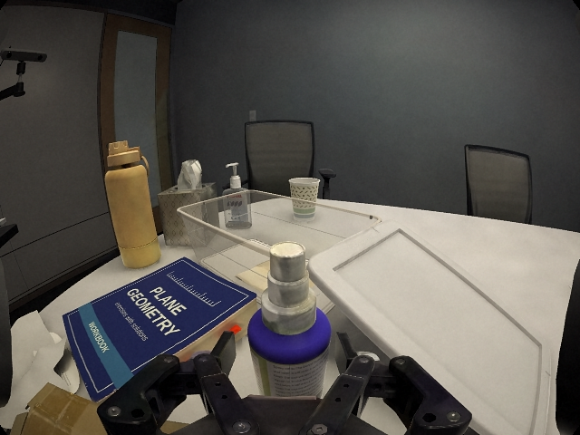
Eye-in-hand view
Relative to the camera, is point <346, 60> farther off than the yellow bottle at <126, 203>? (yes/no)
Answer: Yes
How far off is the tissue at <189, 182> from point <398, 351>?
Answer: Around 523 mm
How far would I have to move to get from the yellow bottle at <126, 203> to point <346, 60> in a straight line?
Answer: Around 1811 mm
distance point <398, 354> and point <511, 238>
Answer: Around 686 mm
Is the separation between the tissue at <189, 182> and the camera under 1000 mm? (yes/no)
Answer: Yes
